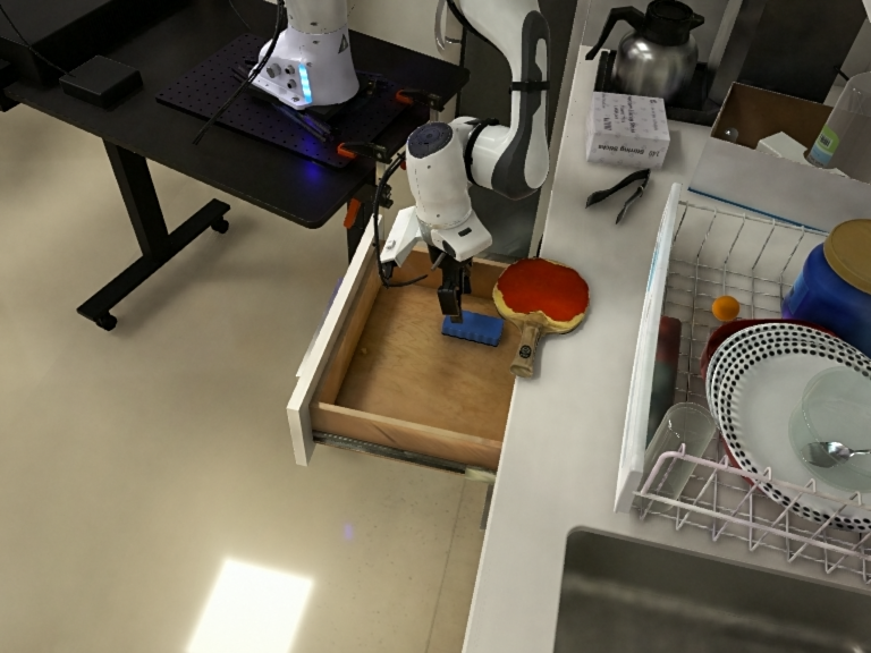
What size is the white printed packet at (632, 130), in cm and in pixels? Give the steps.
Actual size: about 16.0 cm
Endpoints: (586, 126), (669, 134)
Size in pixels = sqrt((669 - 586)^2 + (134 - 126)^2) = 83 px
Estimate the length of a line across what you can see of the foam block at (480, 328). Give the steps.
Actual size: about 10.7 cm
Endpoints: (443, 320), (501, 333)
Size in pixels = sqrt((501 - 443)^2 + (333 - 320)^2) = 59 px
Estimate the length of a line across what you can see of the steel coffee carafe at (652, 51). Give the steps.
Actual size: about 20.6 cm
Endpoints: (598, 38), (697, 63)
Size in pixels = sqrt((697 - 598)^2 + (63 - 38)^2) = 102 px
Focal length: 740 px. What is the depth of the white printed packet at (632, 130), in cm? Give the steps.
Distance = focal length * actual size / size in pixels = 740 * 16.0 / 83 = 142.7 cm
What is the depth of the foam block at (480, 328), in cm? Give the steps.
Distance = focal length * actual size / size in pixels = 740 * 10.7 / 59 = 134.2 cm
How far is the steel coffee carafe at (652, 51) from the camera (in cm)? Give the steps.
Distance = focal length * actual size / size in pixels = 740 * 20.6 / 102 = 149.5 cm
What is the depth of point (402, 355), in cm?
129.7
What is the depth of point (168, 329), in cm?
221.8
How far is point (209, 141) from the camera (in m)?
1.424
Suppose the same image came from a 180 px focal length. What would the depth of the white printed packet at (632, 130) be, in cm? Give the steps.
Distance = focal length * actual size / size in pixels = 180 * 16.0 / 83 = 34.7 cm
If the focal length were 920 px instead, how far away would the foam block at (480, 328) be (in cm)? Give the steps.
Distance = focal length * actual size / size in pixels = 920 * 10.7 / 59 = 166.8 cm
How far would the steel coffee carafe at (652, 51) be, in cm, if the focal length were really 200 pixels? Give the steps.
Distance = focal length * actual size / size in pixels = 200 * 20.6 / 102 = 40.4 cm
